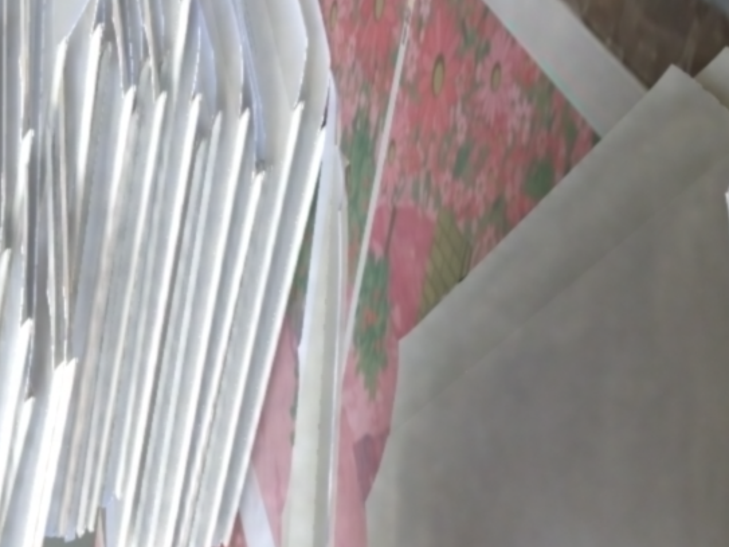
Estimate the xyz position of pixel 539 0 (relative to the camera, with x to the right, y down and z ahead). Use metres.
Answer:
(0.034, -0.054, 0.366)

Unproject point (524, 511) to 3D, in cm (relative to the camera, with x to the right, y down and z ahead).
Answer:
(2.9, 4.4, 33.1)

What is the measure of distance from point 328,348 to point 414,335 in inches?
7.23

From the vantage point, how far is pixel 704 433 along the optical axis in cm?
26.1

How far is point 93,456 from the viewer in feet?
2.008

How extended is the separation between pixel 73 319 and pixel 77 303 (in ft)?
0.065

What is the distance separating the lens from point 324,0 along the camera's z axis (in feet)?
1.854

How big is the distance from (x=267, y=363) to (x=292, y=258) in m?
0.044

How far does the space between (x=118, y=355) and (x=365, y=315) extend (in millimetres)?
131

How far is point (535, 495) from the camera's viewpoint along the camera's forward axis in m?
0.327

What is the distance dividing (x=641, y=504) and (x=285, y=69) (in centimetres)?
31.0

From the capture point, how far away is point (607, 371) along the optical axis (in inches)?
11.74

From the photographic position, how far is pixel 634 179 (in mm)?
295

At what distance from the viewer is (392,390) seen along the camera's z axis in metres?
0.449

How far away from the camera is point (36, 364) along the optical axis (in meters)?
0.540

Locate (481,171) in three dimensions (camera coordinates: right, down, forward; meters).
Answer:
(0.025, -0.022, 0.393)

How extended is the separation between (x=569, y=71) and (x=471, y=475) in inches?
3.23

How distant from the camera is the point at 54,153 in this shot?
1.834ft
